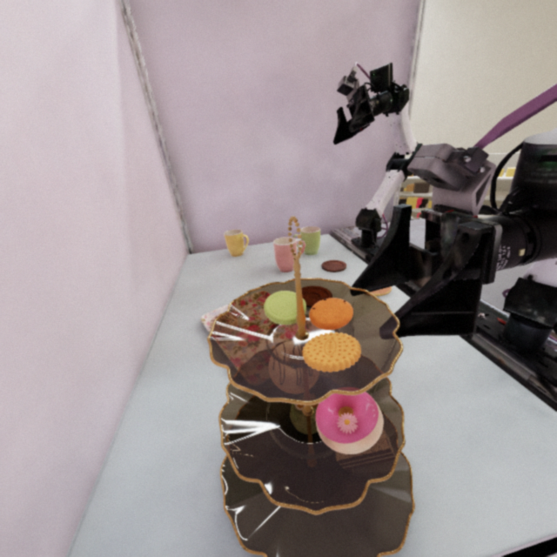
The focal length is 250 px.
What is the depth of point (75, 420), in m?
0.339
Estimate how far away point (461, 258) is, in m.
0.197
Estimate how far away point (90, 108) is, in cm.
51.0
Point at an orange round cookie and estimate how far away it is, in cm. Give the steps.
Location: (328, 312)
Opposite edges: (309, 313), (353, 313)
Size in pixels = 353 - 309 = 44 px
Actual size ≈ 4.5 cm
Depth = focal length * actual size / size in pixels = 250 * 4.5 / 44 = 25.6 cm
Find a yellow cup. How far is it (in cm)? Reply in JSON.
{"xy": [233, 241], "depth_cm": 104.8}
